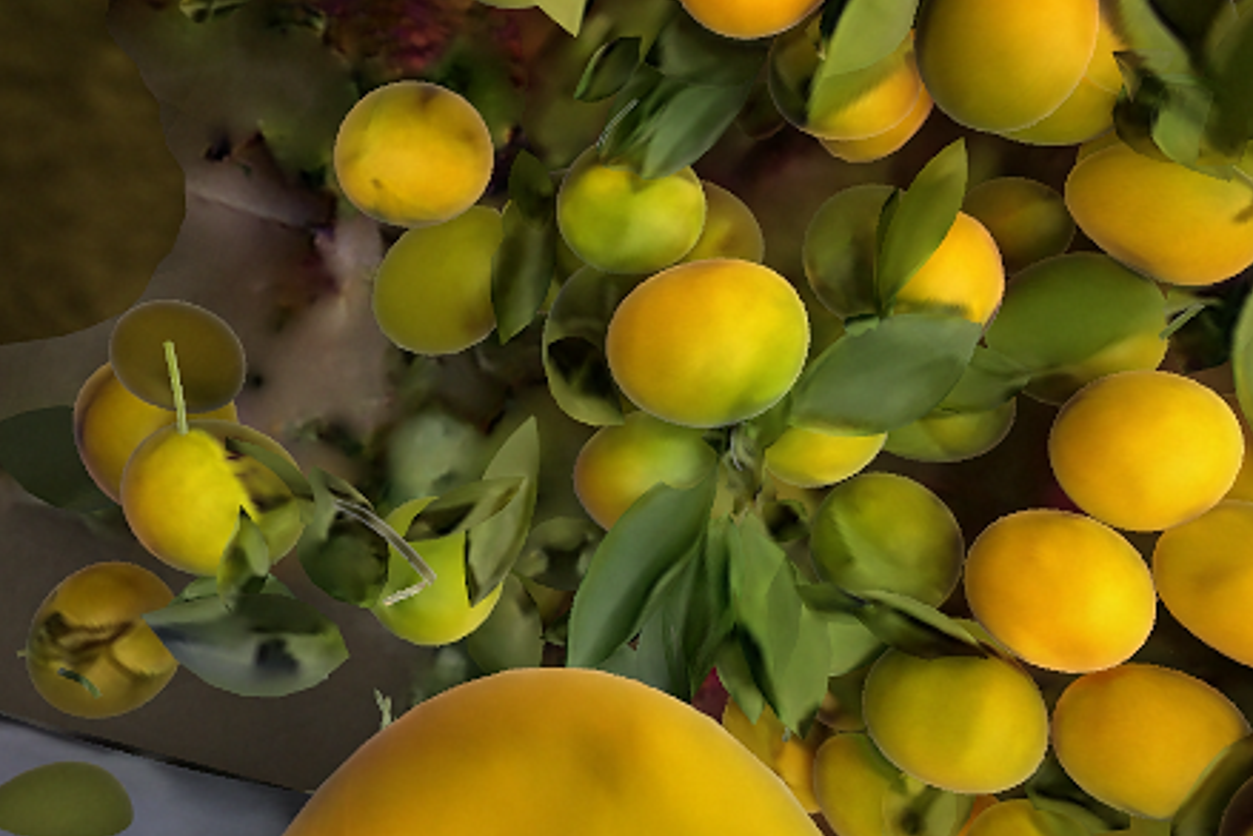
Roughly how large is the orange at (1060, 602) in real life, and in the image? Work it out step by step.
Physical span ~ 5.0 cm
Edge pixels: (1060, 510), (1060, 669)
Apparent span = 669 - 510 = 159 px
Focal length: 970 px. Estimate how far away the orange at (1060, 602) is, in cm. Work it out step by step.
Distance from the camera = focal length * physical span / apparent span = 970 * 5.0 / 159 = 30.5 cm
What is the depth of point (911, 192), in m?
0.329
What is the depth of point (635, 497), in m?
0.323
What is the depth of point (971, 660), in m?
0.324
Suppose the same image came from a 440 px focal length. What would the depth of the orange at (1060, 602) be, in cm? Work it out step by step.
Distance from the camera = focal length * physical span / apparent span = 440 * 5.0 / 159 = 13.8 cm
